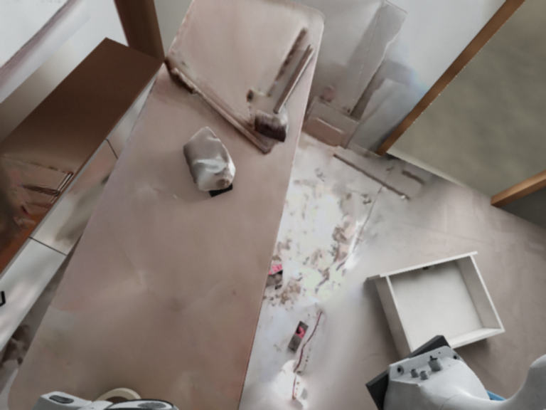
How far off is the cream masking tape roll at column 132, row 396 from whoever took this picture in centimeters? 52.1 cm
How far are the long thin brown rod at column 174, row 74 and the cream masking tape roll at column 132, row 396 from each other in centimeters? 73.5 cm
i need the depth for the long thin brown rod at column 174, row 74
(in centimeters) 80.5 cm
